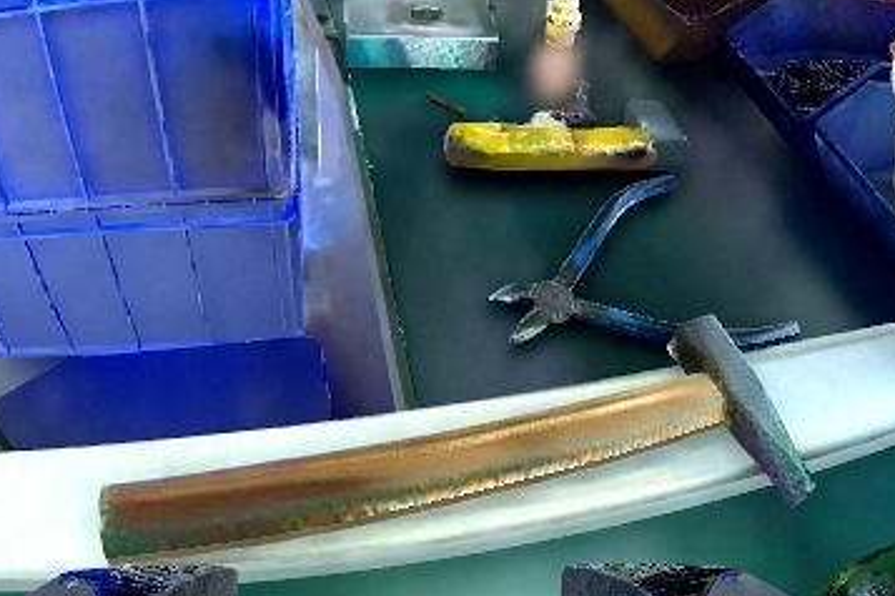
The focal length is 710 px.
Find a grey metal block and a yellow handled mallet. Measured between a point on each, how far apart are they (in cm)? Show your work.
Grey metal block: at (384, 26), depth ≈ 46.1 cm
Yellow handled mallet: at (665, 151), depth ≈ 38.9 cm
Gap in the image plane ≈ 19.1 cm
Depth gap = 46.1 − 38.9 = 7.2 cm
Total distance = √(gap in the image plane² + depth gap²) = √(19.1² + 7.2²) = 20.4 cm
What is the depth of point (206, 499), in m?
0.22
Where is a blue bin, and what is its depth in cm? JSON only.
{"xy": [856, 179], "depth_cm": 35.1}
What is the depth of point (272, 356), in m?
0.87
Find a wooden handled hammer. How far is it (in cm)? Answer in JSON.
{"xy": [655, 409], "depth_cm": 24.7}
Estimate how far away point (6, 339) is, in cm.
115.1
